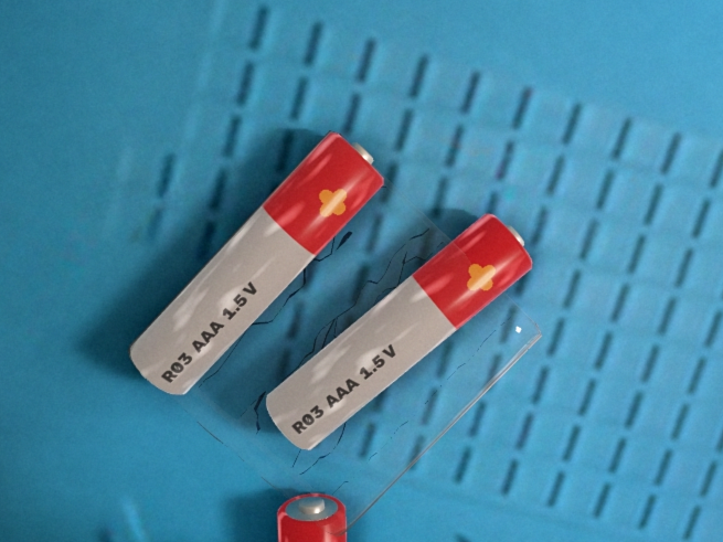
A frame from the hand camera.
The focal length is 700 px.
What distance separates pixel (452, 484) from the camera?
11.1 centimetres
Please estimate how far pixel (704, 541) lies from pixel (709, 198).
5.7 centimetres
How far away does pixel (615, 27) sit from the point where this was shot?
10.2 centimetres
Please report the distance between the lens and pixel (254, 187).
10.4 centimetres
